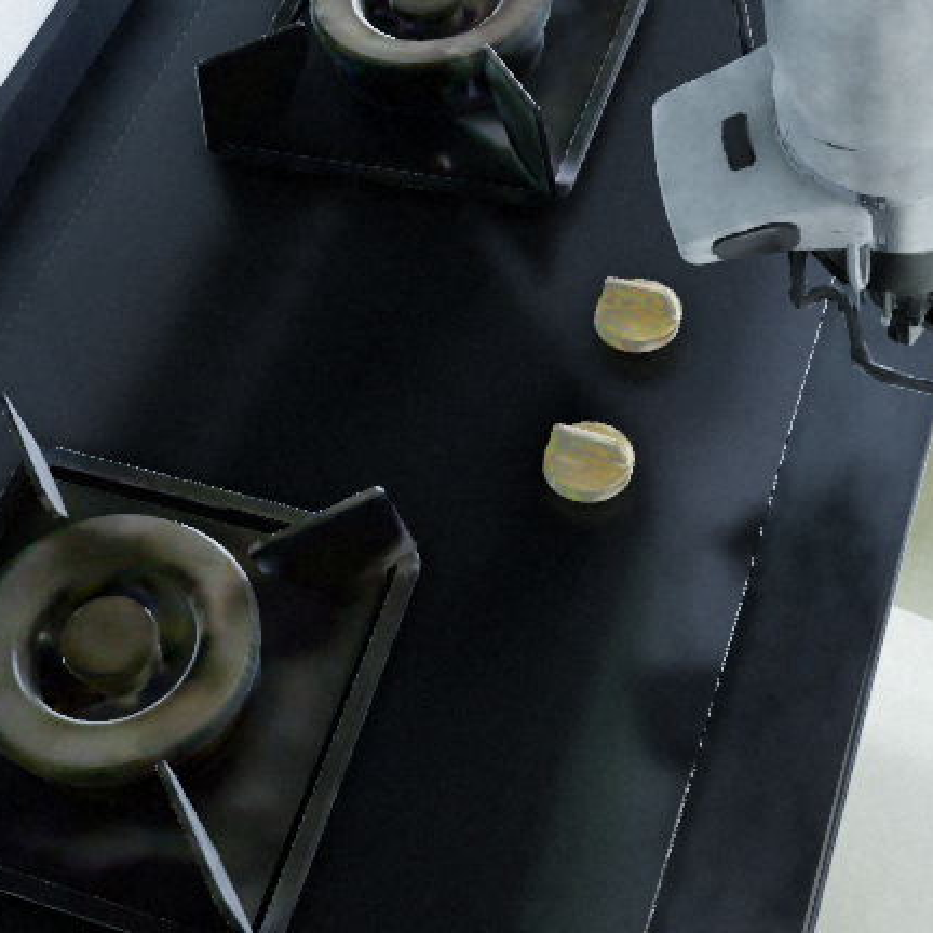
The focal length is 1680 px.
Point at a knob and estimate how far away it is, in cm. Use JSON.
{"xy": [590, 467], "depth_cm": 79.1}
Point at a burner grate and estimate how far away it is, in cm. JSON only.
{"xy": [370, 523], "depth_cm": 75.5}
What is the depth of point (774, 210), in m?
0.58
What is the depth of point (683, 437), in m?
0.81
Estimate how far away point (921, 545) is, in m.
1.46
